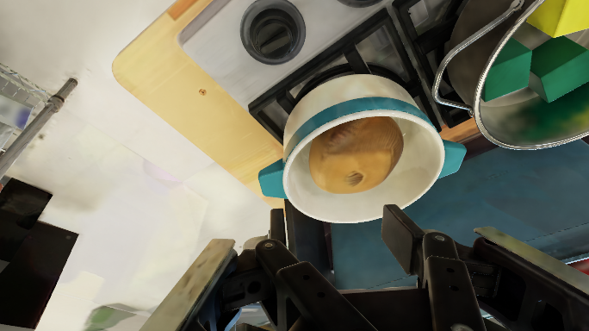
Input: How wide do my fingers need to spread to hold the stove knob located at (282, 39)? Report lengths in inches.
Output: 1.4 in.
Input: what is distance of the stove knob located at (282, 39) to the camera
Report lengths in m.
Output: 0.210 m.
